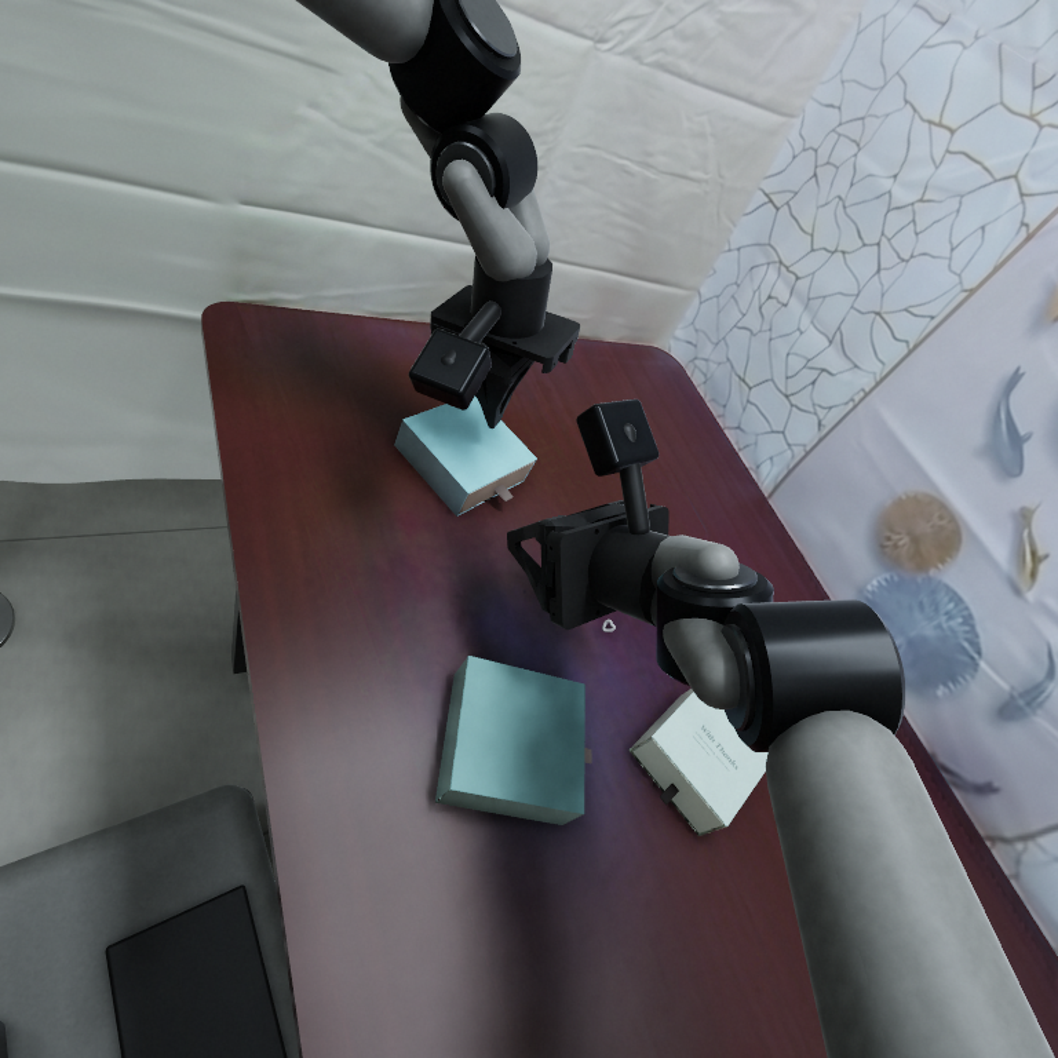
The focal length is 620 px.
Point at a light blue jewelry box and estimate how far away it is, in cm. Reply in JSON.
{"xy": [535, 723], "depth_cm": 43.0}
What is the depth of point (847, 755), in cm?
22.3
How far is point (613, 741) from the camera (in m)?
0.486
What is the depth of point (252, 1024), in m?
0.713
